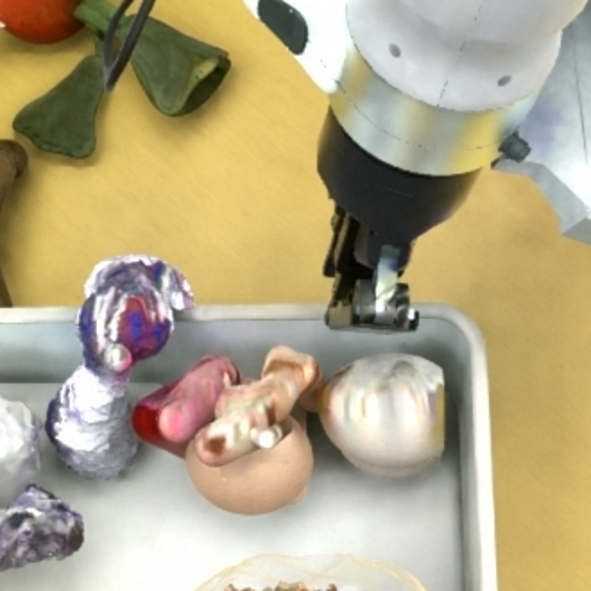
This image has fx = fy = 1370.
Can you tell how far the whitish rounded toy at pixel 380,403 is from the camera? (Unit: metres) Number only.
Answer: 0.718
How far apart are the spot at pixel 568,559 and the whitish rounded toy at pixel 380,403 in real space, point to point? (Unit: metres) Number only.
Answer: 0.223
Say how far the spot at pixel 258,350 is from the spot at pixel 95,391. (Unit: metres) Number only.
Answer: 0.106
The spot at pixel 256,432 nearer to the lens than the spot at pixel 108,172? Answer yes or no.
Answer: Yes.
